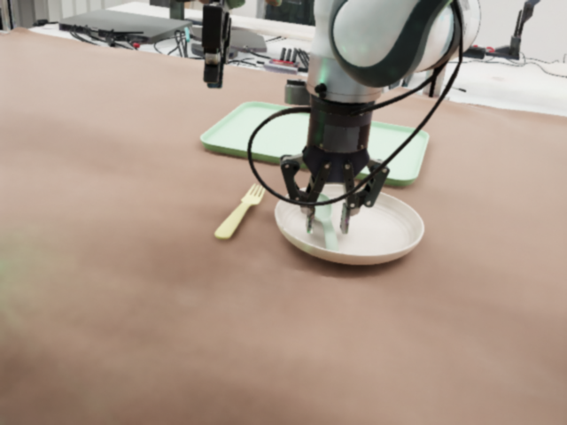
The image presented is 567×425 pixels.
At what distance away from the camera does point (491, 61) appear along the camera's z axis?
193.2 centimetres

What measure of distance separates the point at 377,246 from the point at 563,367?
0.27m

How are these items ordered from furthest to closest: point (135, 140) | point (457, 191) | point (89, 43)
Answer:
point (89, 43), point (135, 140), point (457, 191)

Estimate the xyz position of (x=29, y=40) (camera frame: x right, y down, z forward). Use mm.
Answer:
(-675, -458, 1664)

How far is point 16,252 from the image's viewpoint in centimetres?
74.7

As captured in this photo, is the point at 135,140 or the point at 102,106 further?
the point at 102,106

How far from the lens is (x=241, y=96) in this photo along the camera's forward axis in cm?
137.4

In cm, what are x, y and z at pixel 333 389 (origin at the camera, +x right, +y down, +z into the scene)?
(4.7, 16.5, 58.3)

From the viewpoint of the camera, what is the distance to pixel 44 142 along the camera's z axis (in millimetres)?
1053

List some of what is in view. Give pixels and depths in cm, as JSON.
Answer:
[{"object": "yellow fork", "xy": [230, 224], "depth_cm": 83.4}]

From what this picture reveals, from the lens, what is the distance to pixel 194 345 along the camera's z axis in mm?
623

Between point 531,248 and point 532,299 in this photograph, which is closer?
point 532,299

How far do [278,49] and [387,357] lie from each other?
1385 mm

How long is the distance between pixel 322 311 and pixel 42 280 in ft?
1.04

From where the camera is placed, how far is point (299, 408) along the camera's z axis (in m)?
0.56

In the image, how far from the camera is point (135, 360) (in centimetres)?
59.7

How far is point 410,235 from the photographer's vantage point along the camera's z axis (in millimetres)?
836

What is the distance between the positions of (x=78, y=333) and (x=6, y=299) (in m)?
0.10
